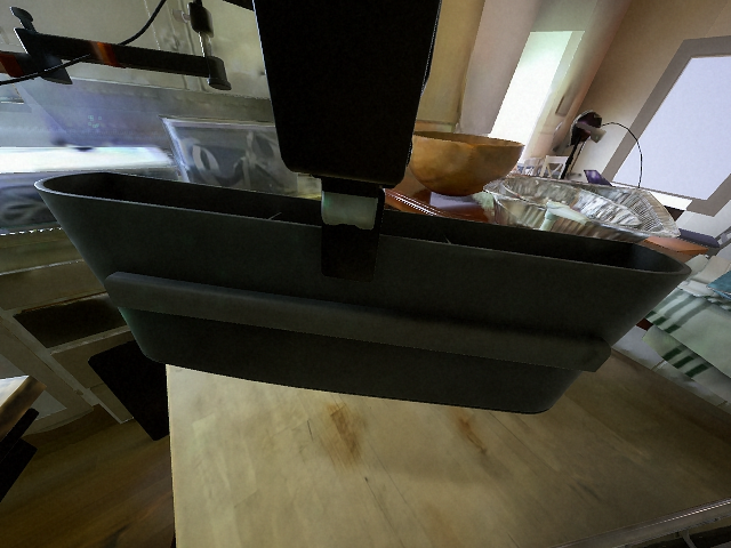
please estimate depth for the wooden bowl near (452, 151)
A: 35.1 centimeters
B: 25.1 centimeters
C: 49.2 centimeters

C: 49.2 centimeters

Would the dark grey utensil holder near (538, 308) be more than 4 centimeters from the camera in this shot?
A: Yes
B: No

A: Yes

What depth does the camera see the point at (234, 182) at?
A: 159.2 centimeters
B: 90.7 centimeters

B: 90.7 centimeters

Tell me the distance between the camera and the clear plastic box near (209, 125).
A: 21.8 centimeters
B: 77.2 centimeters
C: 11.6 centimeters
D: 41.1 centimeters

B: 77.2 centimeters

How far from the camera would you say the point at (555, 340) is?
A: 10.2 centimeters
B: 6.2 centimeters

A: 10.2 centimeters

